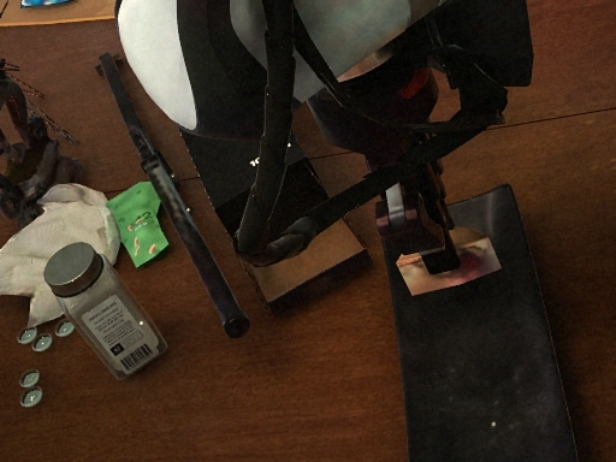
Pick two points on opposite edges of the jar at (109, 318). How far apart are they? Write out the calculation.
Actual size: about 4.8 cm
Opposite edges: (84, 338), (137, 299)
Size in pixels = sqrt((137 - 84)^2 + (338 - 299)^2) = 66 px
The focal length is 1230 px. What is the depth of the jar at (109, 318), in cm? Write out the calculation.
Depth = focal length * actual size / size in pixels = 1230 * 4.8 / 66 = 89.5 cm
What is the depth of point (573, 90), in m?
0.96
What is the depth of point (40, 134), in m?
1.11
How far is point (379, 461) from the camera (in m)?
0.79
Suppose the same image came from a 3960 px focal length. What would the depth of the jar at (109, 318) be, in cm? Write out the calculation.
Depth = focal length * actual size / size in pixels = 3960 * 4.8 / 66 = 288.0 cm
